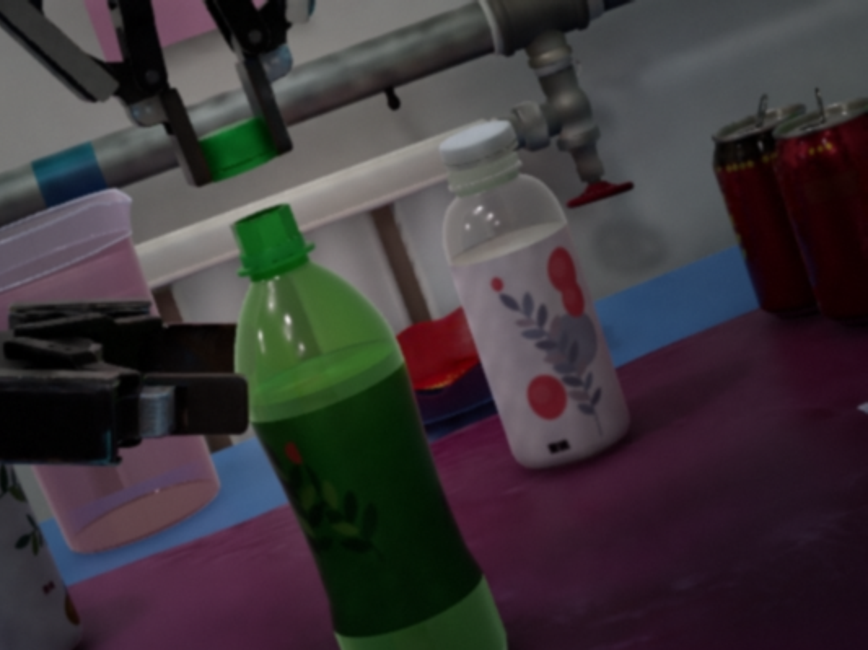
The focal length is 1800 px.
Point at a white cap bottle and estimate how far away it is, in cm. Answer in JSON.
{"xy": [564, 373], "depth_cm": 91.8}
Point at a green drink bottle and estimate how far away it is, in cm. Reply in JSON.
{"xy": [295, 315], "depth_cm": 67.3}
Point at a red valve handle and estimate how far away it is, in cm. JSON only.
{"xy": [595, 189], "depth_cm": 129.4}
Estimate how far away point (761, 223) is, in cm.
102.1
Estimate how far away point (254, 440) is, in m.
1.255
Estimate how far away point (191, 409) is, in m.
0.647
